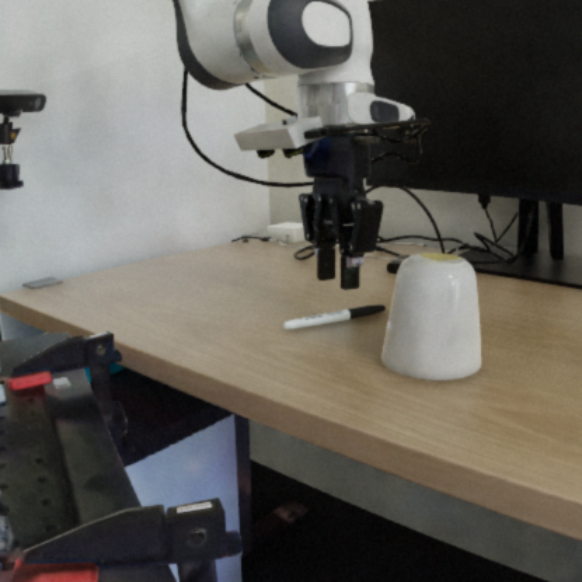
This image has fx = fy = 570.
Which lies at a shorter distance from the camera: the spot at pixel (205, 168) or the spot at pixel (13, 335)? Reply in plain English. The spot at pixel (13, 335), it seems.
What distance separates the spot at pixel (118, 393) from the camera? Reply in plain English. Looks like 38 inches.
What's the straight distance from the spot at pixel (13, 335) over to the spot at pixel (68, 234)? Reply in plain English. roughly 8 inches
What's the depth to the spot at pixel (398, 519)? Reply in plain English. It's roughly 57 inches from the lens.
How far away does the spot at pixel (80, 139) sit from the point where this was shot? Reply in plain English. It's roughly 37 inches from the lens.
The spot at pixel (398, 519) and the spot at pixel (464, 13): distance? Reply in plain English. Around 48 inches.
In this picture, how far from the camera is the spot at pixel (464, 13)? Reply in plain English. 35 inches.
